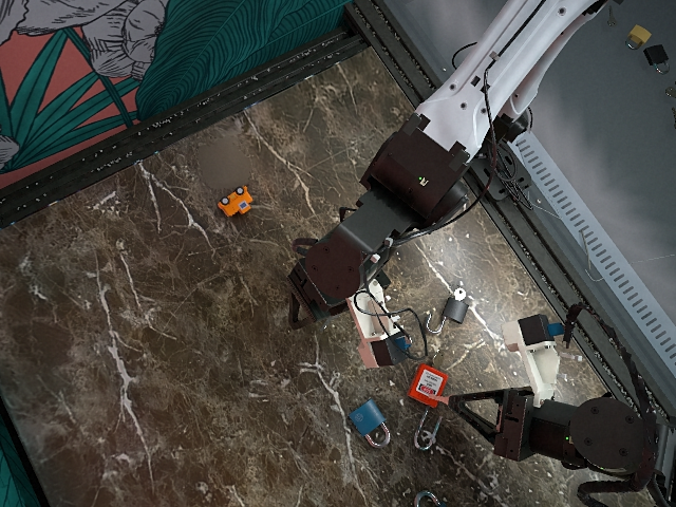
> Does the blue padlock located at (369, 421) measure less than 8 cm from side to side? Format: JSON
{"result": true}
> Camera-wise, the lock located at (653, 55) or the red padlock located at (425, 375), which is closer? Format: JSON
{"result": "red padlock"}
